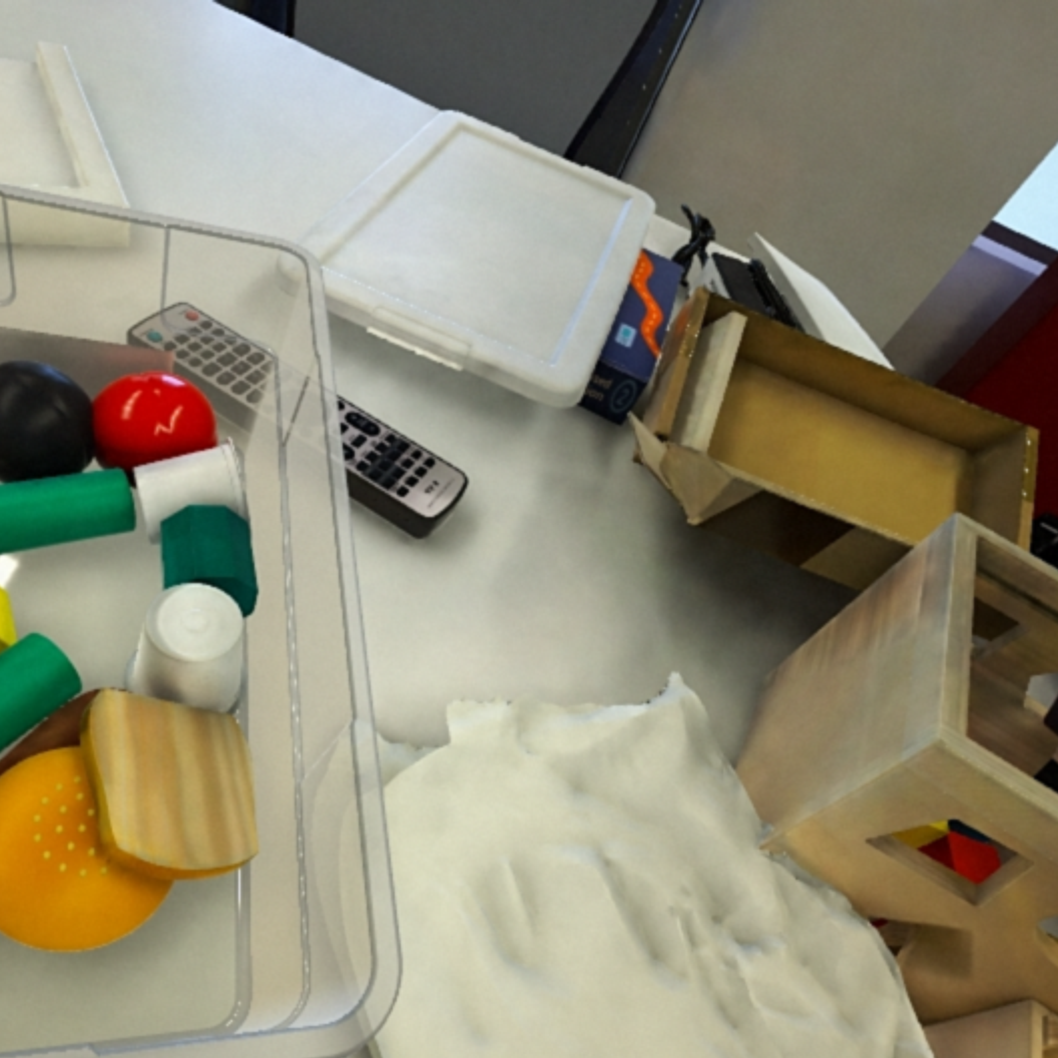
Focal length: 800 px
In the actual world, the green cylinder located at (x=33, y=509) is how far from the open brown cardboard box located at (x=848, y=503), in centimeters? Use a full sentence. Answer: The distance from the green cylinder located at (x=33, y=509) to the open brown cardboard box located at (x=848, y=503) is 51.3 cm.
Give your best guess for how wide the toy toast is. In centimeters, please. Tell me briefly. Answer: The width of the toy toast is 6.3 cm.
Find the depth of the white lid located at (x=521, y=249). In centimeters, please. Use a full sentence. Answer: Measured from the camera, the white lid located at (x=521, y=249) is 57.7 cm away.
